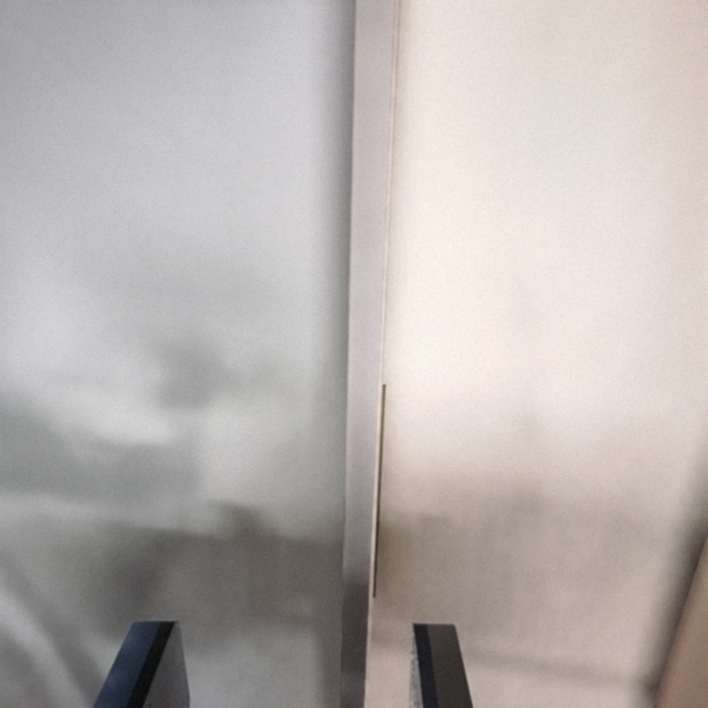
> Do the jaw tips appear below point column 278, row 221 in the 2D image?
Yes.
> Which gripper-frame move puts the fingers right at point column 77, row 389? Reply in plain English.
5.6 cm left, 3.2 cm up and 4.6 cm forward from the fingertips.
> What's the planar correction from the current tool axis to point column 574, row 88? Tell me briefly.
The gripper should go 5.1 cm right and 9.6 cm up.
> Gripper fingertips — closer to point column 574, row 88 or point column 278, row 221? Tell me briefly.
Point column 278, row 221 sits closer.
